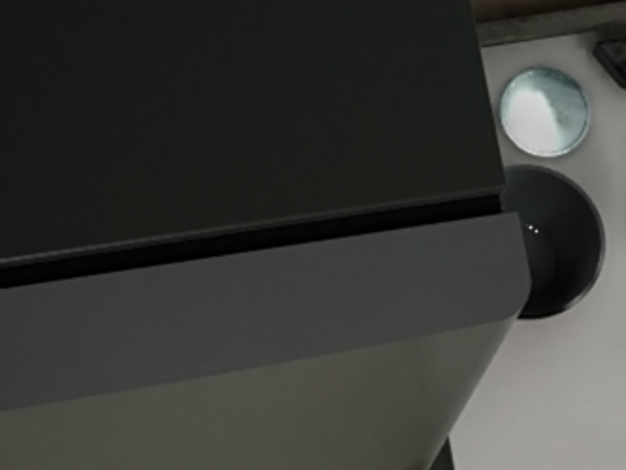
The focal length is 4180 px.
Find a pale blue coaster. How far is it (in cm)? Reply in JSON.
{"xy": [557, 117], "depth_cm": 353.5}
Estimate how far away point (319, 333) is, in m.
2.584
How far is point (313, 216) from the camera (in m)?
2.608
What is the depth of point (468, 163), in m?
2.631
